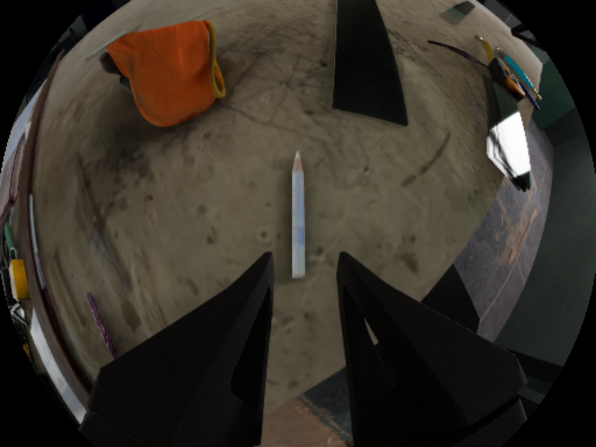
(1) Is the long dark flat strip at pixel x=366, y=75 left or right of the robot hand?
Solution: Right
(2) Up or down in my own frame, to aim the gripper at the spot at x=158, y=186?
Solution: Up
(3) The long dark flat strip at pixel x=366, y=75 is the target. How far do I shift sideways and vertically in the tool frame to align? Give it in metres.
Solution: 0.059 m to the right, 0.101 m up
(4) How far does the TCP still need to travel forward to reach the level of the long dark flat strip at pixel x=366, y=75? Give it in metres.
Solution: 0.132 m
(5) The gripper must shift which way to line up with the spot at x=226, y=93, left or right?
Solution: Left
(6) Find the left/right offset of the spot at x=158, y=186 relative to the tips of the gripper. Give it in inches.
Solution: 4.4 in to the left
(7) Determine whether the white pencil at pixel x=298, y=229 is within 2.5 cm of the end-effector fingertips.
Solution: No
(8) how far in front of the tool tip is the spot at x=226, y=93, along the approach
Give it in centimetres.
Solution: 11.8 cm
